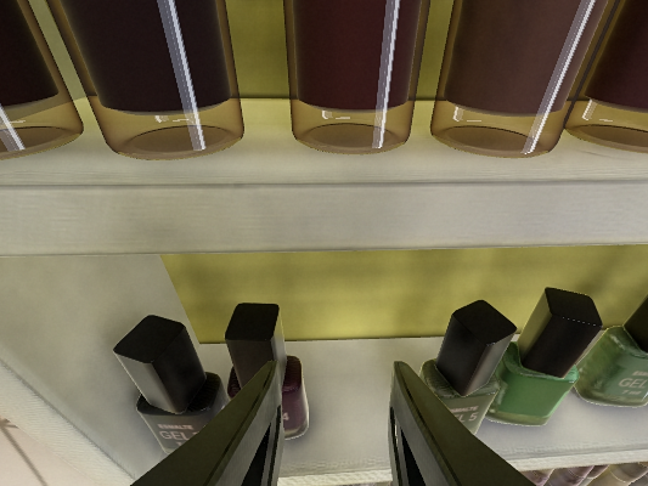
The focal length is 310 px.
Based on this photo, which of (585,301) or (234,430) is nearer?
(234,430)

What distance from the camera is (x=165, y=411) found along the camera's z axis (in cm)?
12.4

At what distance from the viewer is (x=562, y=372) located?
0.125m

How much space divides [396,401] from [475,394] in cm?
6.9

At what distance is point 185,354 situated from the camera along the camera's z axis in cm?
11.7

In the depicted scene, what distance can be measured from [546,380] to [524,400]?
1.7 cm

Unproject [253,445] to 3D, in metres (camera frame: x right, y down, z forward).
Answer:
(-0.014, 0.042, 0.064)

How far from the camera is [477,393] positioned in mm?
126

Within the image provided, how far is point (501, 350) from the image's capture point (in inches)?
4.40

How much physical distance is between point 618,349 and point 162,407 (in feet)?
0.681

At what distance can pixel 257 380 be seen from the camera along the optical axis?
80 millimetres

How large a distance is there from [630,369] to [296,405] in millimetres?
161

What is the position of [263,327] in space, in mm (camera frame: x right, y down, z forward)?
(-22, 31, 112)

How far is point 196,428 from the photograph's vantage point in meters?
0.130

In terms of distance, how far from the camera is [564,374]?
12.6cm

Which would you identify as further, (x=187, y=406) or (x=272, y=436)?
(x=187, y=406)

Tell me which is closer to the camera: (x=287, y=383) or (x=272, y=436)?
(x=272, y=436)
